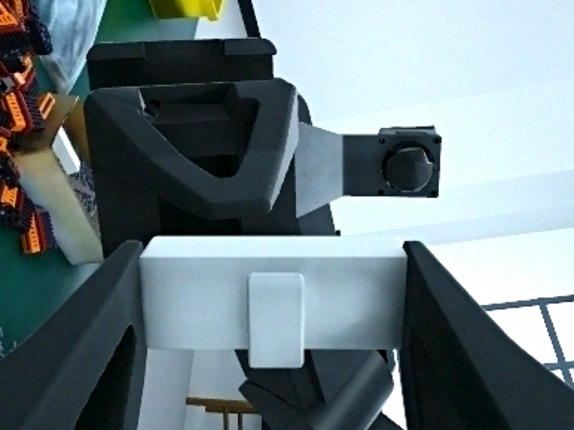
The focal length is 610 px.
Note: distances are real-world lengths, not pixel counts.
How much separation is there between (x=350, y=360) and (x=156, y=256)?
0.365 metres

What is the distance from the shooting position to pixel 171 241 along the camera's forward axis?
113mm

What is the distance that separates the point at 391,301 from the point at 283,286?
0.020 meters

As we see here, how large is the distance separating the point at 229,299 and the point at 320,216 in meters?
0.275

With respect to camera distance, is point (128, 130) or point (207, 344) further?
point (128, 130)

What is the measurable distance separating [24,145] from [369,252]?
0.480 m

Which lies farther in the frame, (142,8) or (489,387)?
(142,8)

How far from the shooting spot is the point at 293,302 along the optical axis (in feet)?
0.348

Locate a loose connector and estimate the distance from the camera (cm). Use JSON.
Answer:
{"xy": [40, 226], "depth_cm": 53.0}

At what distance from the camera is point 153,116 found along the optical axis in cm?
18.9

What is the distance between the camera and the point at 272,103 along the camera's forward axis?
0.188 metres

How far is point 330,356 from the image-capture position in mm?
426

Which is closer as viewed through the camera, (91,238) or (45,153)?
(45,153)

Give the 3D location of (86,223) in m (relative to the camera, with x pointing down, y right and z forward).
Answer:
(0.008, -0.186, 0.567)

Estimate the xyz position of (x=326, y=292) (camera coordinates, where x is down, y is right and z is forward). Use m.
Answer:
(0.014, 0.007, 0.108)

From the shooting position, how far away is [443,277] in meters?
0.094

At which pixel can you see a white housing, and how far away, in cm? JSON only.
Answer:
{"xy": [274, 296], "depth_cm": 10.6}

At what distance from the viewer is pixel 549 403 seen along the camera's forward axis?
0.066 meters

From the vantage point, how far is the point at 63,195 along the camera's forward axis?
54.3cm
